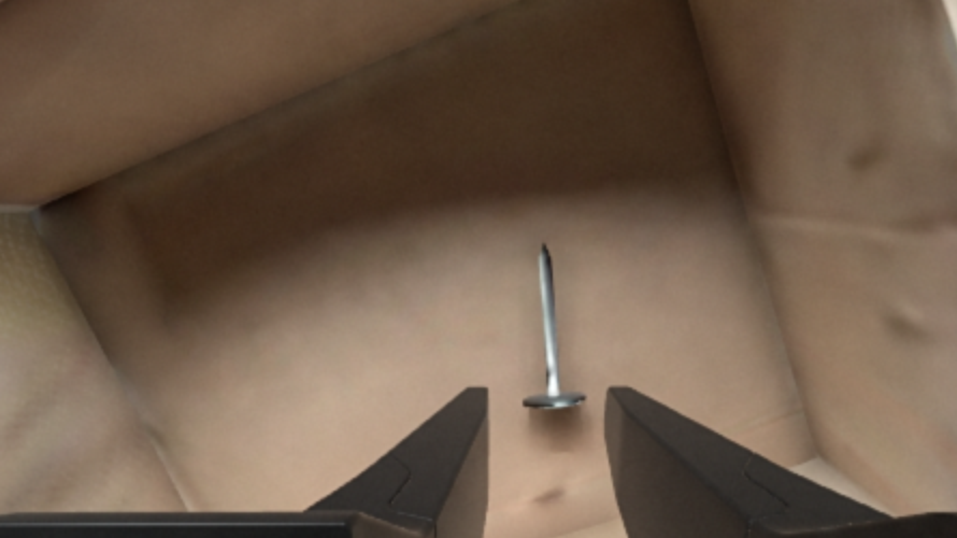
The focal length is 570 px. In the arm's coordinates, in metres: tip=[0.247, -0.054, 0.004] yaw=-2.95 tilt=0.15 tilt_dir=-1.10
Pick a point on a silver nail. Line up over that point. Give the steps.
Silver nail: at (564, 401)
Where the gripper would land: (539, 356)
Error right in the picture: about 0.006 m
Error up in the picture: about -0.006 m
Picture right, in the arm's axes = (cos(yaw), sin(yaw)) = (cos(-2.95), sin(-2.95)) = (-0.982, -0.190)
Picture up, in the arm's axes = (-sin(yaw), cos(yaw)) = (0.190, -0.982)
Move = error right * picture right + error up * picture up = 0.006 * (-0.982, -0.190) + (-0.006) * (0.190, -0.982) = (-0.007, 0.005) m
Target = tip + move = (0.247, -0.054) + (-0.007, 0.005) = (0.240, -0.049) m
Length of the move = sqrt((-0.007)^2 + 0.005^2) = 0.009 m
Lined up before moving (within 0.02 m)? 0.009 < 0.02, so yes
